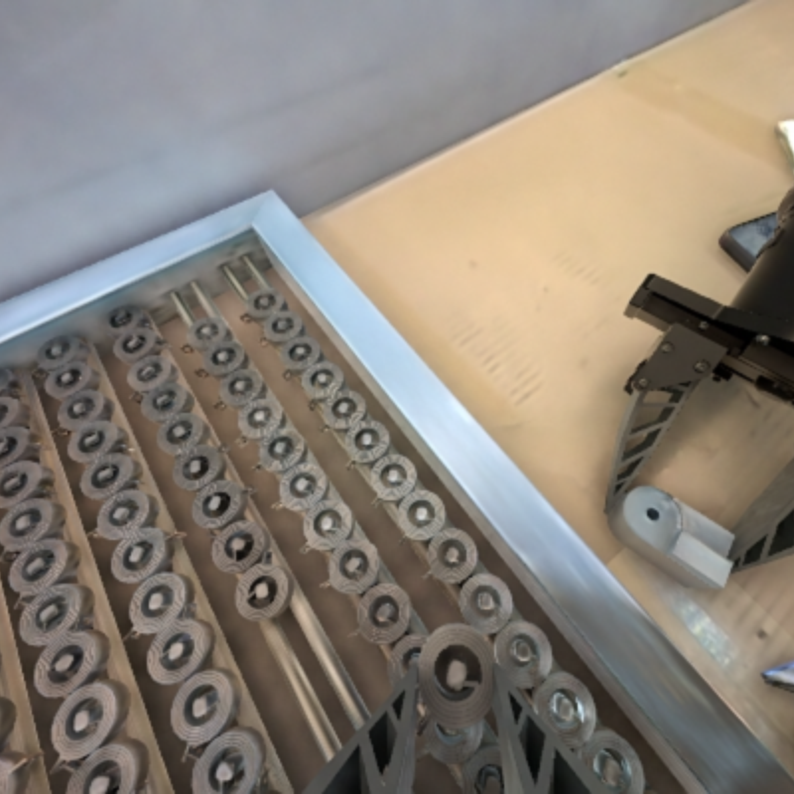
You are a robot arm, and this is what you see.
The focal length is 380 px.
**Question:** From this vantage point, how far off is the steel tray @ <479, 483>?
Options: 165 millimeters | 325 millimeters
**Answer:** 165 millimeters

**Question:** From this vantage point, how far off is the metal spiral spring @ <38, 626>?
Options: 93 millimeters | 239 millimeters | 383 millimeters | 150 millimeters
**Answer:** 150 millimeters

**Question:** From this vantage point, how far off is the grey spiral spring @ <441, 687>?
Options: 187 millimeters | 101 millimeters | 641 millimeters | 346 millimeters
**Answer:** 101 millimeters

